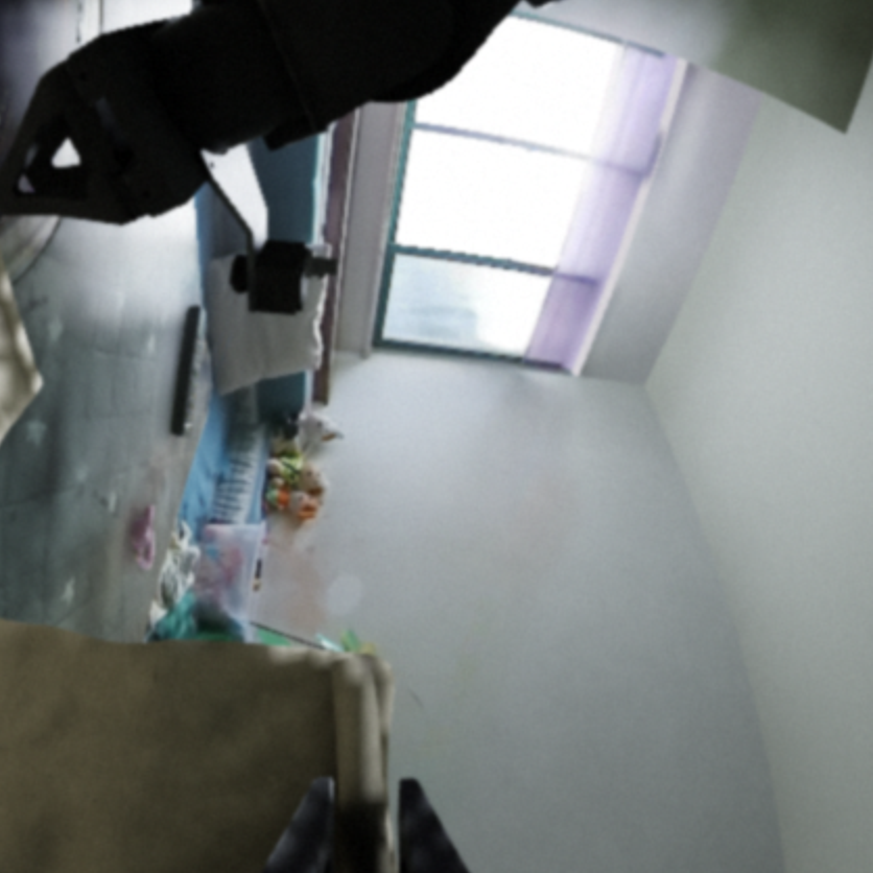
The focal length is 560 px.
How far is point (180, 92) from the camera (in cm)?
16.0
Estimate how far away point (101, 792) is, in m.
0.099
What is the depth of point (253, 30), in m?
0.148
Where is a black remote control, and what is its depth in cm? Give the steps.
Pixel: (186, 376)
Edge pixels: (179, 436), (197, 305)
Size in pixels = sqrt((197 - 179)^2 + (436 - 305)^2) = 132 px
True size: about 15.2 cm
Depth = focal length * true size / size in pixels = 560 * 15.2 / 132 = 64.5 cm
